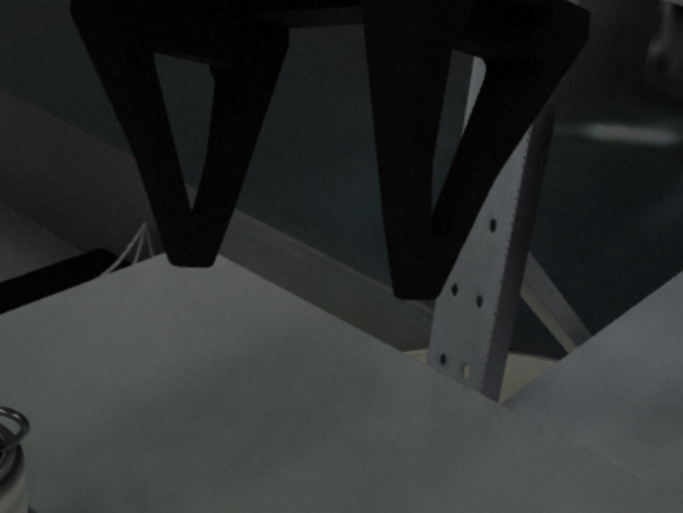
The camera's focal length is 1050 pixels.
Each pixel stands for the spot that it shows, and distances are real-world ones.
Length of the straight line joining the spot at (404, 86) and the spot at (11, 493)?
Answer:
7.7 inches.
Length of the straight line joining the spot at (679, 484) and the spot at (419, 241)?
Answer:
22.0 inches.
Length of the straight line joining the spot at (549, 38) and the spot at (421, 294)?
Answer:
2.6 inches.
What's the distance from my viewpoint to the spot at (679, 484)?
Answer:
28.6 inches.
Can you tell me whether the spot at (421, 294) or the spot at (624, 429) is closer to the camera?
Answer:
The spot at (421, 294).
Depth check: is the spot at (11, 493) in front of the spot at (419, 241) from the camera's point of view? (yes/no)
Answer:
No.
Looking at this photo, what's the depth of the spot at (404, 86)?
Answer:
8.7 inches.
